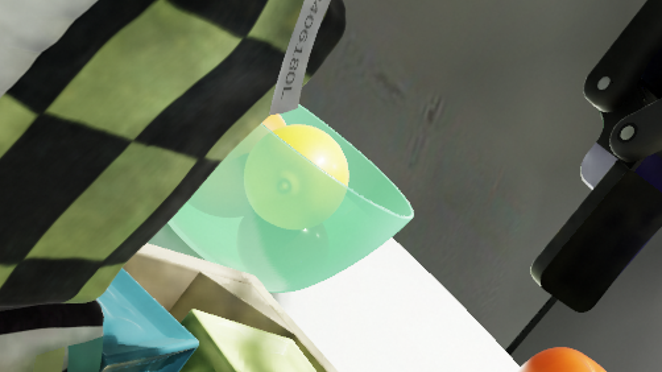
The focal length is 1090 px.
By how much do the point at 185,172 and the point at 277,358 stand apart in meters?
0.18

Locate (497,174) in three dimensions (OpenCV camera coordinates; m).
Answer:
(0.335, -0.023, 2.184)

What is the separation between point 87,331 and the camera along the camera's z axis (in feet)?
0.71

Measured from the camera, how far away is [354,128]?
178.8cm

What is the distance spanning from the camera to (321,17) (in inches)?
6.81

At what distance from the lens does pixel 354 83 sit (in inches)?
67.46

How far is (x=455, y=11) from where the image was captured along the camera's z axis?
1.76 meters

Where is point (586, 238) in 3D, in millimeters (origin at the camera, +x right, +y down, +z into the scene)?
(65, 13, 277)

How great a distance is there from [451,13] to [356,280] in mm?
1057

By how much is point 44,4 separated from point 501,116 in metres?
1.96

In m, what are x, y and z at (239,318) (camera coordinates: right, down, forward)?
(-0.033, 0.047, 0.391)

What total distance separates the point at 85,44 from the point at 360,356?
1.637ft

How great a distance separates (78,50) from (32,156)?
0.02m

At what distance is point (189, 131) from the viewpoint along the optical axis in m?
0.18

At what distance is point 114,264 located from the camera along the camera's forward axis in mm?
202

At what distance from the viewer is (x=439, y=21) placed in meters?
1.75

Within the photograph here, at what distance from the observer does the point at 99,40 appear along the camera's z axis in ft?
0.46
